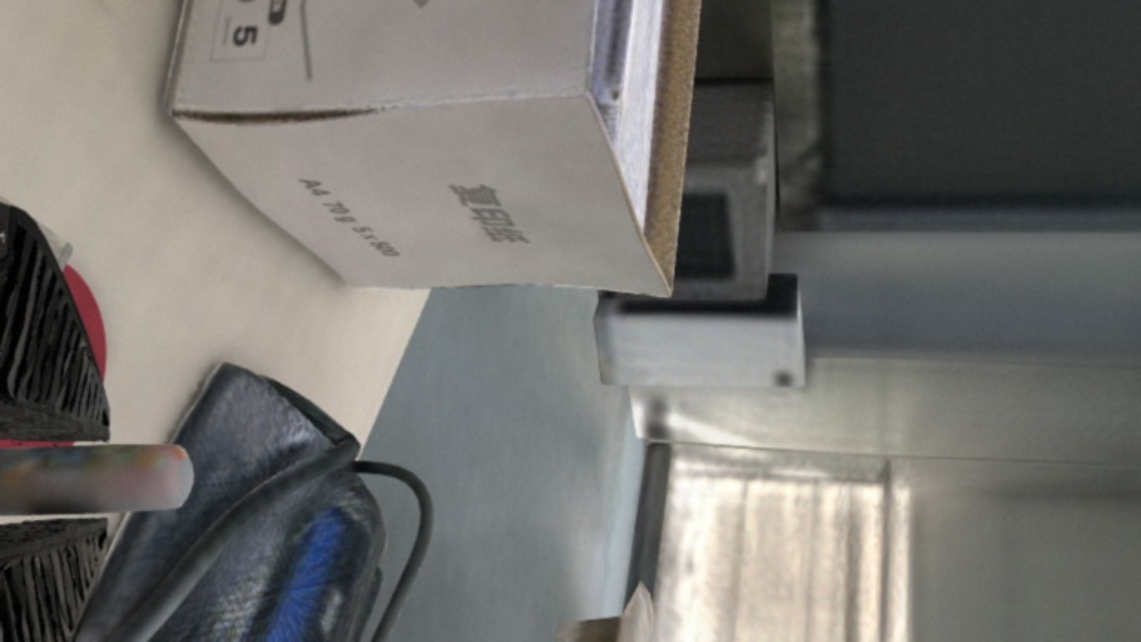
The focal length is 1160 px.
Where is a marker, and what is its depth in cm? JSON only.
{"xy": [119, 486], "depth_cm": 18.1}
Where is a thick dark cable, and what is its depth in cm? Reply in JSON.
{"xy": [239, 513], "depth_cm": 57.7}
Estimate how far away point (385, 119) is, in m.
0.55
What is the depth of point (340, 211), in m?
0.65
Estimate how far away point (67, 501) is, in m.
0.18
